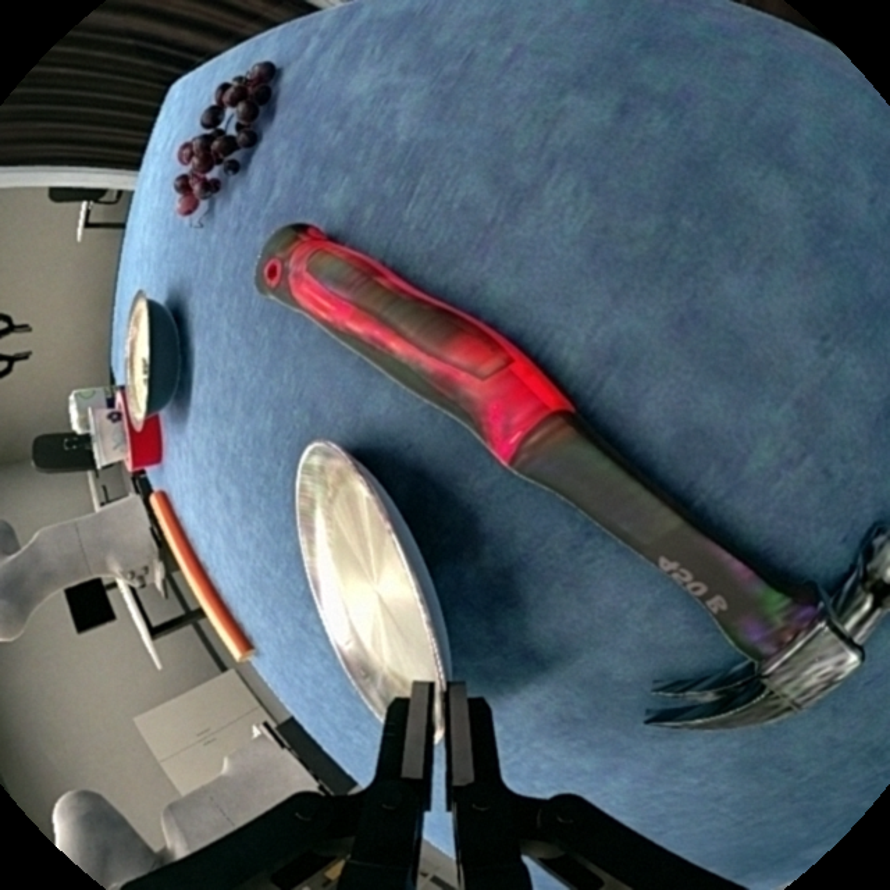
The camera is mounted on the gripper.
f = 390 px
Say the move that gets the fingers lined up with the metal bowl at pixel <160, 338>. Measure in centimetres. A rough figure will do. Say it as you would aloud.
Left by twenty-four centimetres; up by thirteen centimetres
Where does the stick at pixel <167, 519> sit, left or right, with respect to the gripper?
Left
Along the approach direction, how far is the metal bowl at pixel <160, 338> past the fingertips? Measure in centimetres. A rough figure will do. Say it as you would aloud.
Twenty centimetres
